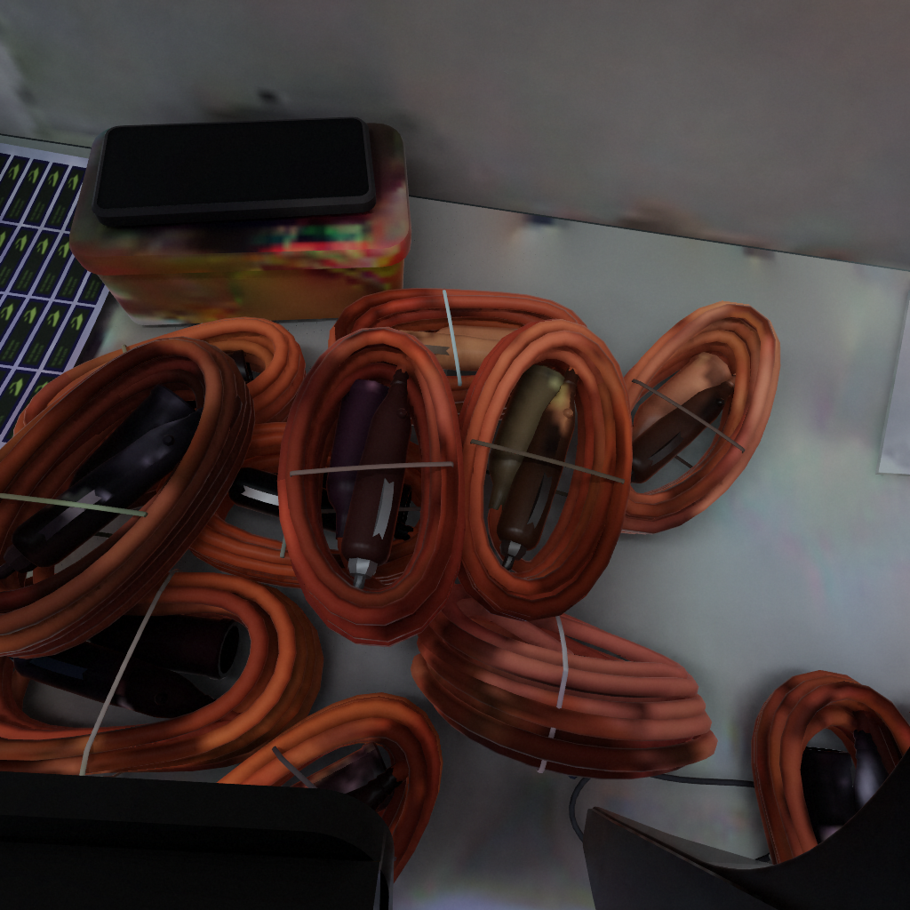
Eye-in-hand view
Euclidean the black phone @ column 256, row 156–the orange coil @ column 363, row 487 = 21.1 cm
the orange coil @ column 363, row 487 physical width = 7.6 cm
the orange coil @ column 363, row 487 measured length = 13.7 cm
